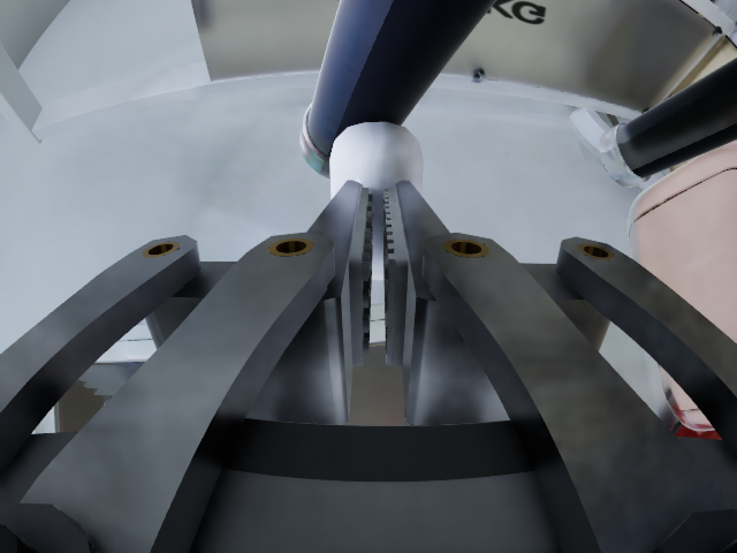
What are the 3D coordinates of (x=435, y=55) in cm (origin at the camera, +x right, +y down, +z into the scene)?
(1.5, -4.9, 6.9)

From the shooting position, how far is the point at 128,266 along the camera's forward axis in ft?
0.134

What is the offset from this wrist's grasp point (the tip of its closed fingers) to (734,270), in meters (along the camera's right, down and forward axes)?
(0.560, 0.007, 0.239)

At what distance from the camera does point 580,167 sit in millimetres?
1021

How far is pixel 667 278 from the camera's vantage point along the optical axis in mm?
451

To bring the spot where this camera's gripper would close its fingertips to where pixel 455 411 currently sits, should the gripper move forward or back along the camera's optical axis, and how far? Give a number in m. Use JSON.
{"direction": "back", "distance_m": 0.054}

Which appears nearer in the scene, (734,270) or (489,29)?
(734,270)

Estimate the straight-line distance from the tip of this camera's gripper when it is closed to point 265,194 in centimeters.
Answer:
80.1

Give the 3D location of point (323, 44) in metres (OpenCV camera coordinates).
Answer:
(-0.097, -0.492, 0.645)

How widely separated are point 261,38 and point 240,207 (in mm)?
401

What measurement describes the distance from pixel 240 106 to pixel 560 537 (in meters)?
1.124

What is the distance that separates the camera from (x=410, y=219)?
69 mm

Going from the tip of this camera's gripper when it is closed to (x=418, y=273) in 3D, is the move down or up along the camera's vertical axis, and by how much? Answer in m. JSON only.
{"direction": "down", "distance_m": 0.016}

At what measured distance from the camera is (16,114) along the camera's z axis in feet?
1.723

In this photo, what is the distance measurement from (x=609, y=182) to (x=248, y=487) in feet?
4.456

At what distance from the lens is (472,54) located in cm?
70.5

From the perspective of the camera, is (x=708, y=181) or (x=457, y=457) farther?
(x=708, y=181)

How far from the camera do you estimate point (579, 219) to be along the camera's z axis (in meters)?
0.941

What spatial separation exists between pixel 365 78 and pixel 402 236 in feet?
0.146

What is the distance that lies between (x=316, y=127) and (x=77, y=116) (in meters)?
0.942

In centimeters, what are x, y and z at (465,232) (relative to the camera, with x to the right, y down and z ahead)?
(24.4, -11.1, 87.0)

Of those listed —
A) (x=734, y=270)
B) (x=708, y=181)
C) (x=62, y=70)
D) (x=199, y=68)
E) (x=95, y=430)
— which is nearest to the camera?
(x=95, y=430)

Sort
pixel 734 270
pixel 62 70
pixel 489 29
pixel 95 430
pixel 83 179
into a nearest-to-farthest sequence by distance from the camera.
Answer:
pixel 95 430 → pixel 734 270 → pixel 489 29 → pixel 83 179 → pixel 62 70

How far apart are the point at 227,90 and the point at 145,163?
34.4 cm

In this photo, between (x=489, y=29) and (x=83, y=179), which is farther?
(x=83, y=179)

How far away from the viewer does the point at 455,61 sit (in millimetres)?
725

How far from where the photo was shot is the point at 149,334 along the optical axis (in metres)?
0.484
